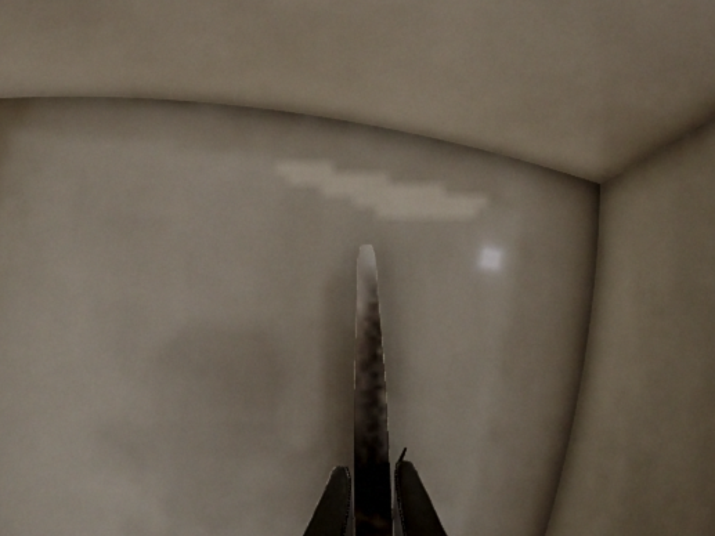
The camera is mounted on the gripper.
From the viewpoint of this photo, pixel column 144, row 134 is 0.136 m away.
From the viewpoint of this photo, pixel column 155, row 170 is 0.134 m away.
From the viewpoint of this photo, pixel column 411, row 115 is 0.123 m away.
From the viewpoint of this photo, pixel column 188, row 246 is 0.131 m away.
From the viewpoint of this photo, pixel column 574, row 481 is 0.111 m away.
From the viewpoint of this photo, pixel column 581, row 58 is 0.074 m away.
